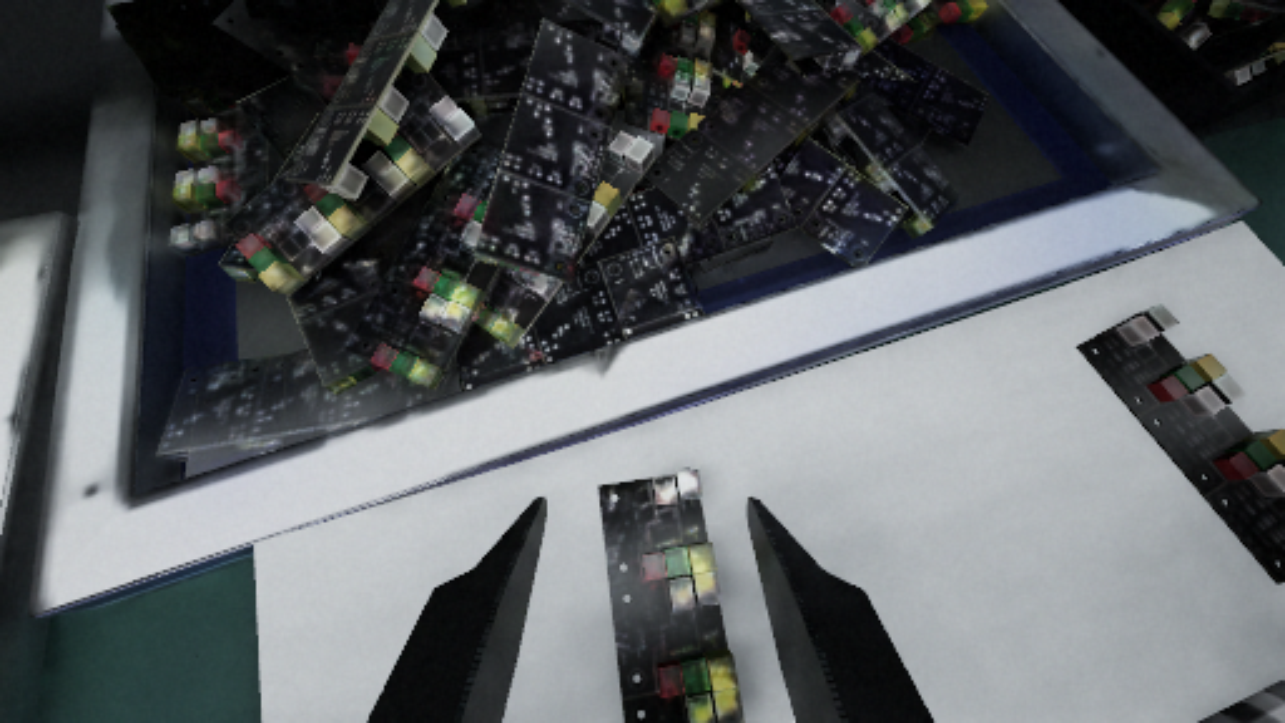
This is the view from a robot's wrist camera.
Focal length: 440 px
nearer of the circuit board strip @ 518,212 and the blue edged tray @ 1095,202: the circuit board strip
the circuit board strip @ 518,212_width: 4 cm
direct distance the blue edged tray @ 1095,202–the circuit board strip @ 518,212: 26 cm
